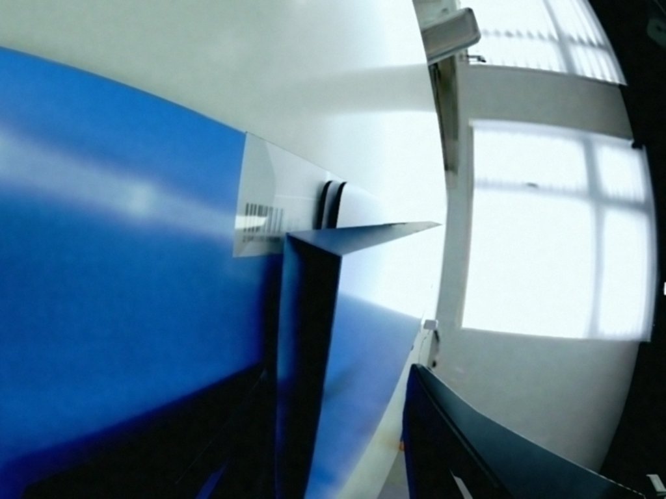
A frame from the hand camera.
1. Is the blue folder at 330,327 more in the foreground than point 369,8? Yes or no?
Yes
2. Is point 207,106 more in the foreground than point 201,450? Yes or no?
No
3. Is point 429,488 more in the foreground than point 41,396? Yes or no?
No
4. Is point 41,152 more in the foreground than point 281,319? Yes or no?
Yes
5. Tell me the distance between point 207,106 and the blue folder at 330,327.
3.7 inches
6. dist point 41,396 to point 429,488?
3.7 inches
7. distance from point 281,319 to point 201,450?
1.8 inches
